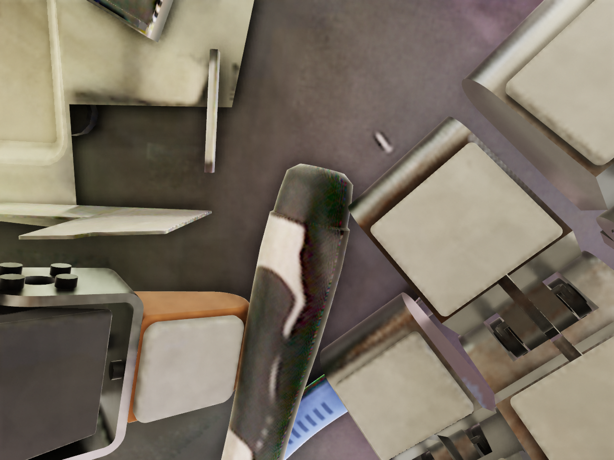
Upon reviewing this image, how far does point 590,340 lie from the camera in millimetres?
62

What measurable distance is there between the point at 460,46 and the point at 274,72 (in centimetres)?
5.9

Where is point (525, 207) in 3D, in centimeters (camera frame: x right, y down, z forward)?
(3.9, -0.4, 6.4)

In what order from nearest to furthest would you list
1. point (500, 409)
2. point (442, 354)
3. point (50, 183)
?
point (500, 409) < point (442, 354) < point (50, 183)

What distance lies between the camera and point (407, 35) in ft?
0.37

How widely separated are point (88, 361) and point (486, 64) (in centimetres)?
9.6

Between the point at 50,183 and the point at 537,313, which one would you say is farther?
the point at 50,183

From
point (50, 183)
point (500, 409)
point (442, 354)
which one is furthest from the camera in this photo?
point (50, 183)

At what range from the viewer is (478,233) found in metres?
0.07

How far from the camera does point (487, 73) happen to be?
0.07m

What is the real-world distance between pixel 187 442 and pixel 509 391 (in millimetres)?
120

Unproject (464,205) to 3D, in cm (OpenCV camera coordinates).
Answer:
(3.0, -0.5, 6.8)

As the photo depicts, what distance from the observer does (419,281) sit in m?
0.07

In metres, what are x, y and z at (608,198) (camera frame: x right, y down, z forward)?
(0.051, -0.005, 0.062)

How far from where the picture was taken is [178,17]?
10.0cm

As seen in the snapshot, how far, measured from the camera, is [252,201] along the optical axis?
0.12 meters

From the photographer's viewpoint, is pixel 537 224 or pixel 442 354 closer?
pixel 537 224

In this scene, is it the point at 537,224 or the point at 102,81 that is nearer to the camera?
the point at 537,224

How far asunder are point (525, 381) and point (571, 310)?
19 mm

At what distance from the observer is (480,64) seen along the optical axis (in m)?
0.07

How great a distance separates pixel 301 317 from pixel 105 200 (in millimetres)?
78

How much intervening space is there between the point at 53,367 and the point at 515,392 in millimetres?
84

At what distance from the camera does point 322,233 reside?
8.5 cm
